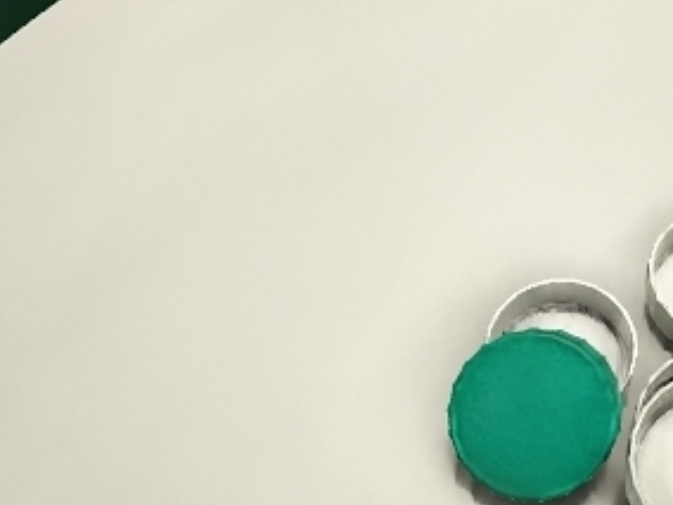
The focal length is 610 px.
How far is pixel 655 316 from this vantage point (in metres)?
0.150

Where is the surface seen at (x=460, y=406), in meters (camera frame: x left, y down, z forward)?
(-0.029, 0.036, 0.138)

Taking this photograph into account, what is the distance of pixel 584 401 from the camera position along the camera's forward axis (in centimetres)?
12.5

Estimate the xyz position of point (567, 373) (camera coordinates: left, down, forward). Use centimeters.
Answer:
(-5.1, 2.7, 12.8)

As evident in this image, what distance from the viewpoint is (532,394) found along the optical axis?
131 mm

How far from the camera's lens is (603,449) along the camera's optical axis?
0.399 feet

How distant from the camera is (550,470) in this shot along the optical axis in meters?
0.126

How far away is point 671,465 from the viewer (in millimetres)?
118

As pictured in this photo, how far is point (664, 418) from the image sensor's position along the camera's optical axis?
0.407 feet

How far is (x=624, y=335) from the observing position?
0.486 ft

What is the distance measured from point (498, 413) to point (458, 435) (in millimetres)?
11

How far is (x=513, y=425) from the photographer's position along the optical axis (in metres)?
0.132

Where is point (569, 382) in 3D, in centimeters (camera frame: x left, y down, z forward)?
(-5.2, 2.9, 12.7)
